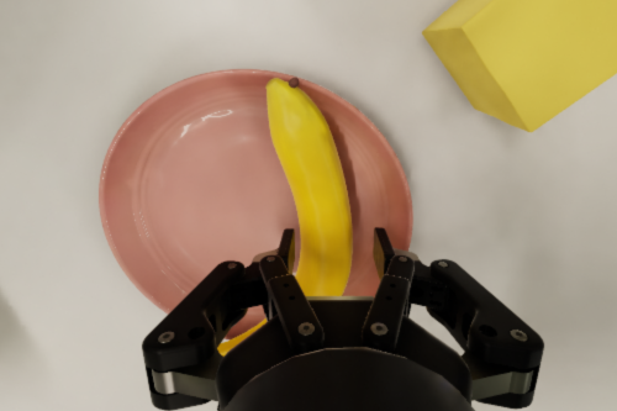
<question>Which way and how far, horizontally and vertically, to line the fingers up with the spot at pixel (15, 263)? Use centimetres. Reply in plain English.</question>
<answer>24.7 cm to the left and 3.5 cm down.</answer>
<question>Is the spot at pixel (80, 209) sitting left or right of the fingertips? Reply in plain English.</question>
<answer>It's left for the spot at pixel (80, 209).</answer>
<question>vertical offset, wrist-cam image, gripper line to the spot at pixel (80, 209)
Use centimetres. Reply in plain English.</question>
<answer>You need 1.2 cm up.</answer>
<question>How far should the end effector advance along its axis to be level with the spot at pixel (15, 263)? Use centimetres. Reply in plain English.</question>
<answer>Still 3.0 cm.</answer>
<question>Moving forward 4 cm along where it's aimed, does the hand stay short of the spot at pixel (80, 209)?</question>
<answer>no</answer>
